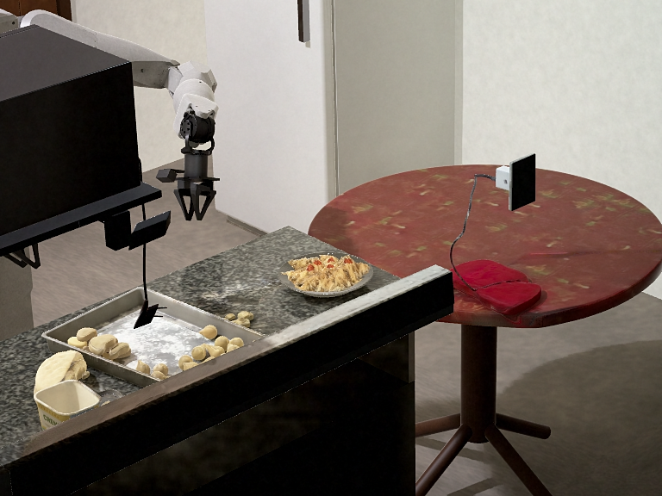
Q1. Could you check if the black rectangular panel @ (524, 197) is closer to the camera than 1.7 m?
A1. no

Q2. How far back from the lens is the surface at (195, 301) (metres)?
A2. ~4.24 m

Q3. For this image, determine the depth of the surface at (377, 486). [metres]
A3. ~4.33 m

